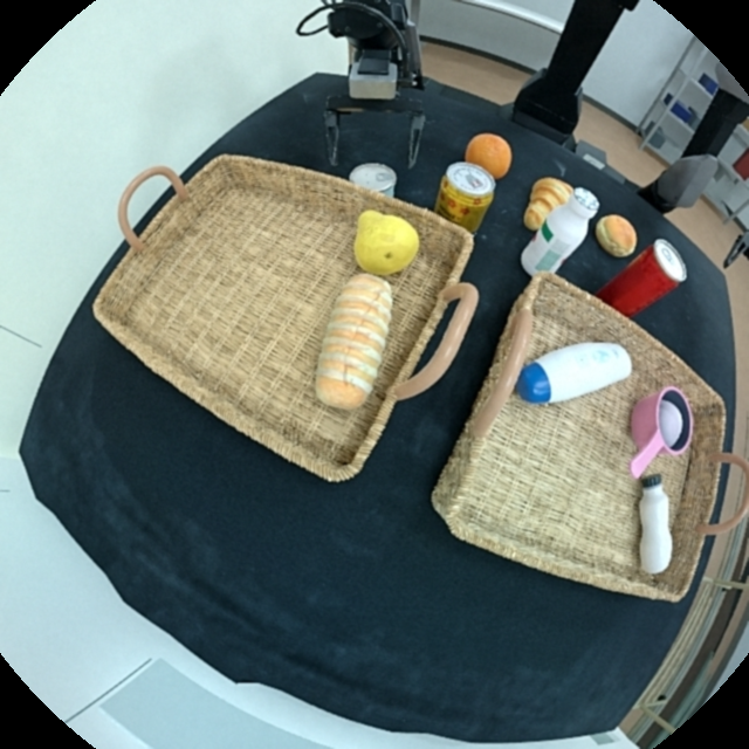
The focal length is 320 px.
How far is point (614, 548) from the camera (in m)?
0.28
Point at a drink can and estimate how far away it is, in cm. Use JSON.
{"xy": [660, 268], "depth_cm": 23.5}
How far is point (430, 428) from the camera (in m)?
0.32
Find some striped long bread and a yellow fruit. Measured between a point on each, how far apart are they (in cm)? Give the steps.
Striped long bread: pixel (366, 317), depth: about 29.6 cm
Yellow fruit: pixel (387, 233), depth: about 29.8 cm
Gap across the image: about 9.0 cm
Depth gap = 29.8 - 29.6 = 0.2 cm
Total distance = sqrt(gap across the image^2 + depth gap^2) = sqrt(9.0^2 + 0.2^2) = 9.0 cm
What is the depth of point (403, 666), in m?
0.25
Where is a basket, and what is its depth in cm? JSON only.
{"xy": [258, 373], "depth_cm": 32.8}
